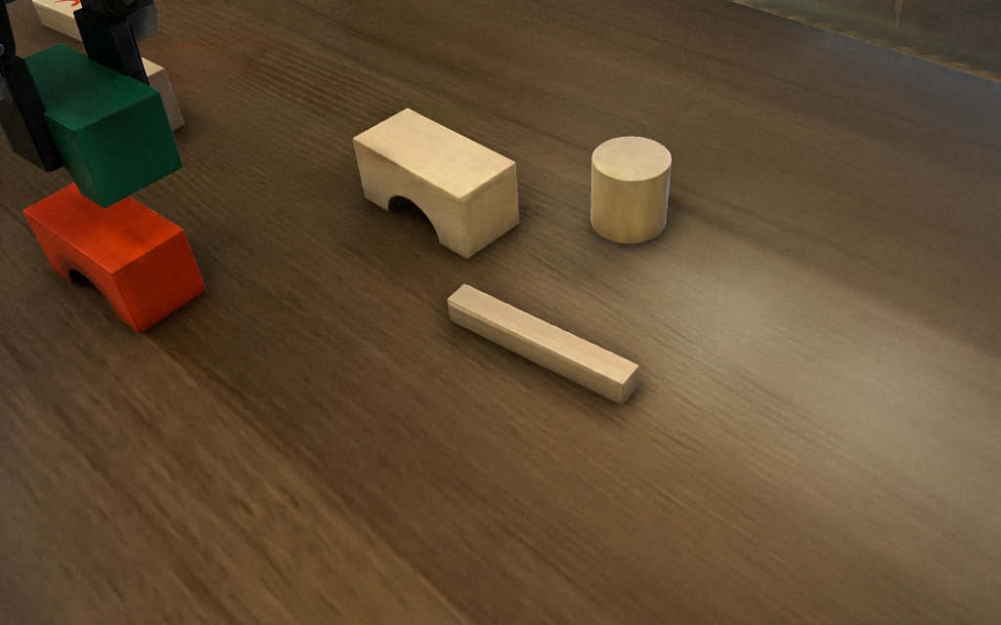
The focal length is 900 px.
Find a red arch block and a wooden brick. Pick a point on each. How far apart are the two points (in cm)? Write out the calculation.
Red arch block: pixel (143, 244), depth: about 31.0 cm
Wooden brick: pixel (508, 333), depth: about 29.7 cm
Gap in the image plane: about 12.9 cm
Depth gap = 31.0 - 29.7 = 1.3 cm
Distance = sqrt(gap in the image plane^2 + depth gap^2) = sqrt(12.9^2 + 1.3^2) = 13.0 cm
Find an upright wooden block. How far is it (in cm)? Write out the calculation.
Location: (646, 166)
Edges: (630, 243), (631, 136)
Size in pixels = sqrt((631 - 630)^2 + (243 - 136)^2) = 107 px
Real size: about 4.0 cm
Distance = focal length * real size / size in pixels = 900 * 4.0 / 107 = 33.6 cm
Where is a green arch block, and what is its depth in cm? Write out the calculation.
Location: (118, 155)
Edges: (52, 137), (160, 94)
Size in pixels = sqrt((160 - 52)^2 + (137 - 94)^2) = 116 px
Real size: about 3.5 cm
Distance = focal length * real size / size in pixels = 900 * 3.5 / 116 = 27.2 cm
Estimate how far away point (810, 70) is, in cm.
42.5
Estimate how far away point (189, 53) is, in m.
0.47
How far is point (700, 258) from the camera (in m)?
0.33
